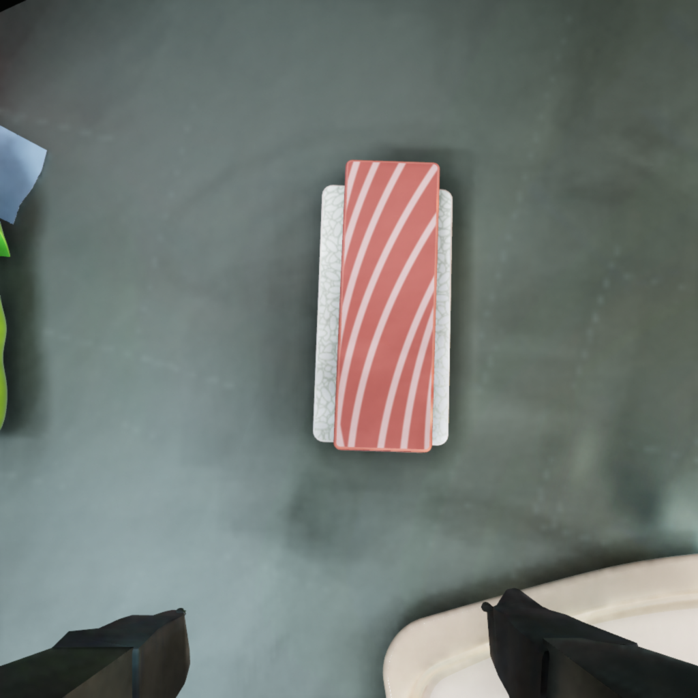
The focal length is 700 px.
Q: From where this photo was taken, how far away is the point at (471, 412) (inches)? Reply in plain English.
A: Maybe 8.1 inches.
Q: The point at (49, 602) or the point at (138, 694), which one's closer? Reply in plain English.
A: Looks like the point at (138, 694).
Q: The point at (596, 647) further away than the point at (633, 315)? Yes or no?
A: no
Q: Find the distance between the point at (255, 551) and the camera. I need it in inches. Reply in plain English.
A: Approximately 7.9 inches.
